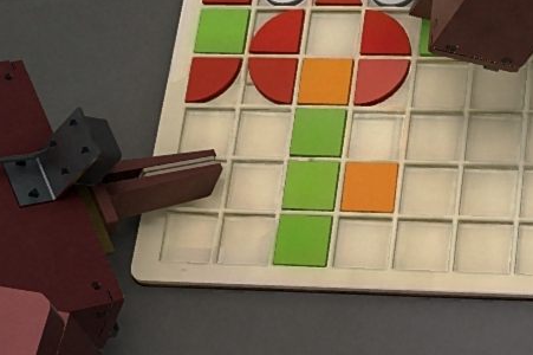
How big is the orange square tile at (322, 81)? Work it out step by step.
Real size ~ 2.7 cm
Opposite edges: (300, 81), (351, 83)
Apparent size = sqrt((351 - 300)**2 + (83 - 81)**2) = 51 px
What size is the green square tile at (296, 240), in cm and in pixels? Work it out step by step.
Real size ~ 2.6 cm
Opposite edges: (276, 239), (329, 242)
Apparent size = sqrt((329 - 276)**2 + (242 - 239)**2) = 53 px
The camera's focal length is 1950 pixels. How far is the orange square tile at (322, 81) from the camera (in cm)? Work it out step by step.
Distance = focal length * real size / apparent size = 1950 * 2.7 / 51 = 103.2 cm
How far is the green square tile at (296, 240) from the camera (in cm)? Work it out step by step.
Distance = focal length * real size / apparent size = 1950 * 2.6 / 53 = 95.7 cm
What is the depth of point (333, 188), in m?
0.951
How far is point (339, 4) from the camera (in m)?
1.004
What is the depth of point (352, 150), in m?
0.965
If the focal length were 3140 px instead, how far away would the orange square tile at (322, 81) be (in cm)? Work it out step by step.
Distance = focal length * real size / apparent size = 3140 * 2.7 / 51 = 166.2 cm
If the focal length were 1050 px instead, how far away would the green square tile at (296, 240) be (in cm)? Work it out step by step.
Distance = focal length * real size / apparent size = 1050 * 2.6 / 53 = 51.5 cm
